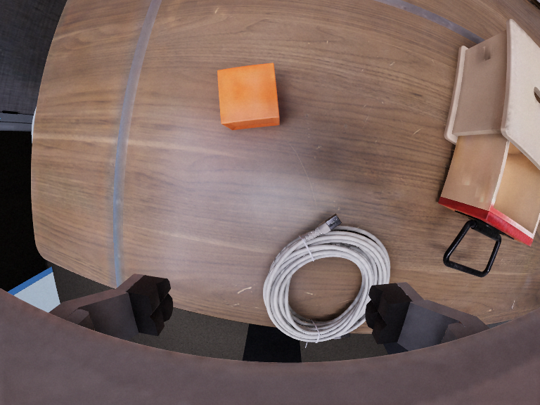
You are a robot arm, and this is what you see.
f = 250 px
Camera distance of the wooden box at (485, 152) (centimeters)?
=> about 19.0 cm
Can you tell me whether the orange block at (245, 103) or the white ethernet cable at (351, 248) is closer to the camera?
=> the orange block
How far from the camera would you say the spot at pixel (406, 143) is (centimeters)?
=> about 26.0 cm
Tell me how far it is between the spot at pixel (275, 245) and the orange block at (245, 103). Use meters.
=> about 0.163 m
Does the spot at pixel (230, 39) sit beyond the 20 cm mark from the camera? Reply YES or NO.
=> YES
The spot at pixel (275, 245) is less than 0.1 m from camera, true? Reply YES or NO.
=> NO
